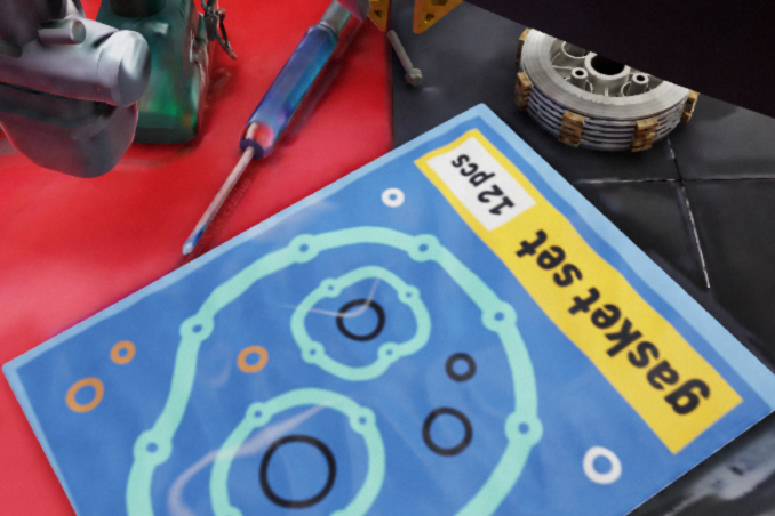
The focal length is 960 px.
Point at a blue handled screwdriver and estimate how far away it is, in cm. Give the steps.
Location: (328, 30)
Endpoints: (247, 119), (279, 140)
Size in the image = √((279 - 247)² + (140 - 119)²) = 38 px
Actual size ≈ 2.3 cm
Distance from the camera = focal length × actual size / size in the image = 960 × 2.3 / 38 = 58.1 cm
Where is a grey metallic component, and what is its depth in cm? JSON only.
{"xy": [62, 105], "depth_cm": 40.7}
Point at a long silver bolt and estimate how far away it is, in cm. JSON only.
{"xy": [414, 73], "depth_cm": 62.4}
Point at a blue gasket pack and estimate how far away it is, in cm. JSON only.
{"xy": [330, 424], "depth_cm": 47.3}
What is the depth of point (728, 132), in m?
0.606
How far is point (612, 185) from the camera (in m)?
0.578
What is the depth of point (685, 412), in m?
0.472
